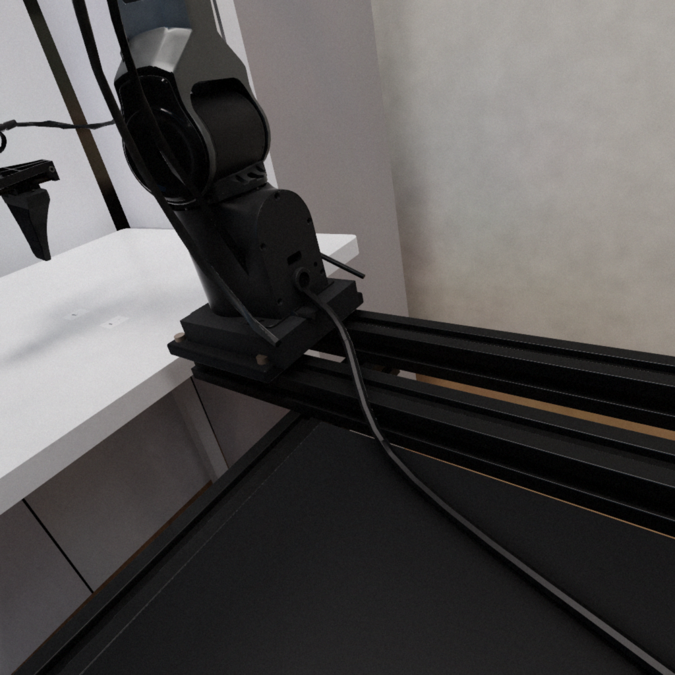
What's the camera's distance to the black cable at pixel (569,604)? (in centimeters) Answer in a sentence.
That's 17.6 centimetres.

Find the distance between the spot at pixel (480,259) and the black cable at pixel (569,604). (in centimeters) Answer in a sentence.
My estimate is 122.3 centimetres.

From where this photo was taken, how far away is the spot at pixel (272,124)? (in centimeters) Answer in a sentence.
I'd estimate 70.9 centimetres.

